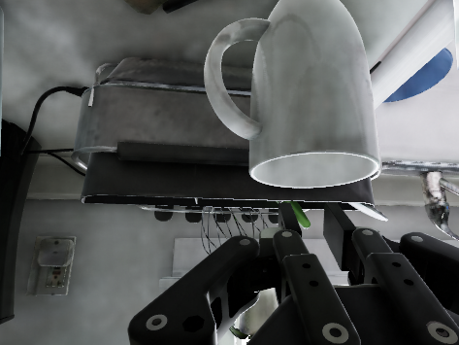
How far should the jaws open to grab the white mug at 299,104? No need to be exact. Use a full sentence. To fit around the white mug at 299,104, the fingers should spread 10 centimeters.
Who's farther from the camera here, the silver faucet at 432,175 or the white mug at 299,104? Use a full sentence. Of the silver faucet at 432,175 and the white mug at 299,104, the more distant from the viewpoint is the silver faucet.
